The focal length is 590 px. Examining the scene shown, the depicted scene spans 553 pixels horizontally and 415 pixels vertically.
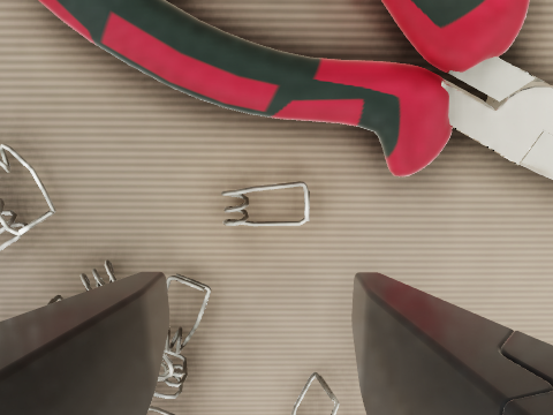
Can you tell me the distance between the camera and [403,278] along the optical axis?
154 millimetres

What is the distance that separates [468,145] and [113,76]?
84mm

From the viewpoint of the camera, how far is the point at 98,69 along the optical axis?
13.1 cm

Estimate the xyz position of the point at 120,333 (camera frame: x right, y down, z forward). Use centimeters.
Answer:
(-2.0, 1.6, 7.4)

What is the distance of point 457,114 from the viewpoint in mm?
123

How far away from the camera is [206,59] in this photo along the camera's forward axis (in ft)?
0.38

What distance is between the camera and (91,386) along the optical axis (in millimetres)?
67

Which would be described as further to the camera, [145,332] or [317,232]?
[317,232]

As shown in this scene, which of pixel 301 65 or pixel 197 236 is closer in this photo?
pixel 301 65

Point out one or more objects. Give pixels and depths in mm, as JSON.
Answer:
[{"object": "metal spring", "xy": [241, 209], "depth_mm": 138}, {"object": "silver spring", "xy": [167, 395], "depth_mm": 161}]

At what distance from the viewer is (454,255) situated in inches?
5.94

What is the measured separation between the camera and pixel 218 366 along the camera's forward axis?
16.6 cm

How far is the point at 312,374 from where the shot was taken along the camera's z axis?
0.17 meters

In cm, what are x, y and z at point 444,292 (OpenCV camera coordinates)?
(4.5, 2.3, 15.6)

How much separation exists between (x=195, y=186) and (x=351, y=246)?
0.04 m

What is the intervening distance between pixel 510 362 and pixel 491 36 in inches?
3.16

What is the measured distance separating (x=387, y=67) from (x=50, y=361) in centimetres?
8.9

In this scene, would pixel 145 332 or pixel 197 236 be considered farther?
pixel 197 236
